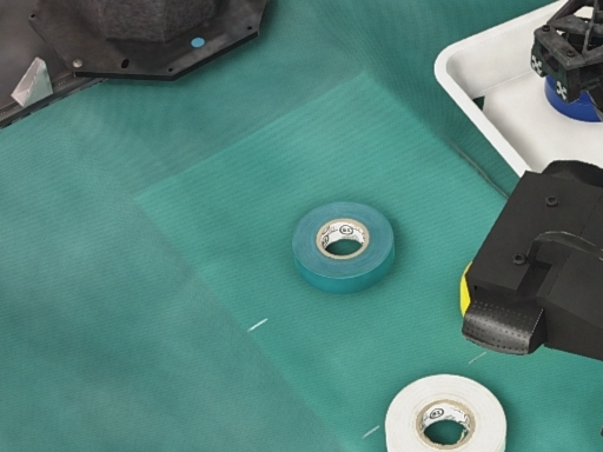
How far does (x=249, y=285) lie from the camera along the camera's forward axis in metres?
0.994

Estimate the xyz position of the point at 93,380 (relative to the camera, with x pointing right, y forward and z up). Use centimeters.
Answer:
(-14.6, 97.4, -10.9)

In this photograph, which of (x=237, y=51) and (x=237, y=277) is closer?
(x=237, y=277)

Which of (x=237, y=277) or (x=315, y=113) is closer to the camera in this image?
(x=237, y=277)

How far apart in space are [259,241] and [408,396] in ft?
0.613

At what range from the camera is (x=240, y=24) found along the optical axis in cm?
117.0

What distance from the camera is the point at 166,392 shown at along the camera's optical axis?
0.962 meters

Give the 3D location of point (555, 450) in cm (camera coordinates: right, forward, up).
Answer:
(16.2, 88.3, -14.3)

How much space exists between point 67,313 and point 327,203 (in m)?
0.210

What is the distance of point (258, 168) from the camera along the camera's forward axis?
3.504 ft

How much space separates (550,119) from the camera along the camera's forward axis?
1.091m

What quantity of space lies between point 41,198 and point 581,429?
1.516 feet

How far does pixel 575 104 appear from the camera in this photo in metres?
1.074

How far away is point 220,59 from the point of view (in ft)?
3.836

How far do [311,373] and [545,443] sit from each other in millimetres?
163

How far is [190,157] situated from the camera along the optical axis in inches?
42.65

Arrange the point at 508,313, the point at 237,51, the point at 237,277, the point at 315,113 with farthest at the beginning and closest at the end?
the point at 237,51 → the point at 315,113 → the point at 237,277 → the point at 508,313
